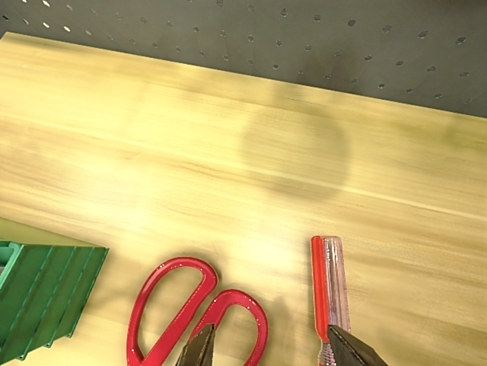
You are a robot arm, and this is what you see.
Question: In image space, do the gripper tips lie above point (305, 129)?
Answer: No.

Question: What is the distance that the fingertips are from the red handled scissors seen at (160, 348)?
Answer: 10.3 centimeters away.

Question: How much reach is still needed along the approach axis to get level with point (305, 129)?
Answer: I'd say 13.5 centimeters.

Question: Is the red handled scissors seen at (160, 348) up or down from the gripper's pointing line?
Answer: Move down.

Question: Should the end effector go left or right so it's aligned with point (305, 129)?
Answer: Right, I think.

